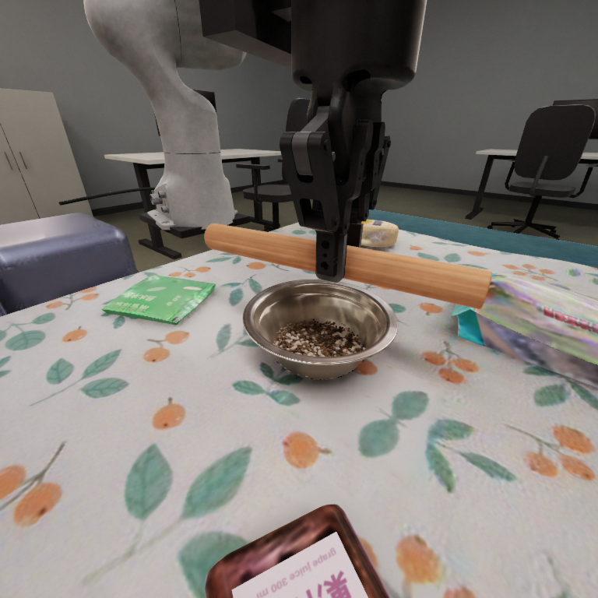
**Question:** Need to know the nearer one: the green packet located at 180,299 or the steel bowl located at 256,321.
**Answer:** steel bowl

**Question:** Estimate the distance that separates the green packet located at 180,299 and the steel bowl located at 256,321. Give it in millimetres. Leave out the unit.
**Answer:** 135

**Question:** Who's closer to the camera, the spot at pixel 251,297 or the spot at pixel 430,501?
**Answer:** spot at pixel 430,501

**Question:** Which is the more faraway one, the wooden rolling pin located at 437,286 or the spot at pixel 263,367?
**Answer:** spot at pixel 263,367

**Question:** The spot at pixel 551,395 and the spot at pixel 136,578: which one is nearer to the camera?
**Answer:** spot at pixel 136,578

**Question:** Which is closest to the camera between the spot at pixel 22,514 and the spot at pixel 501,415?
**Answer:** spot at pixel 22,514

**Question:** Quick check: how far is the spot at pixel 251,297 from the spot at pixel 22,514, in millimetres? Leave out the unit.
**Answer:** 262

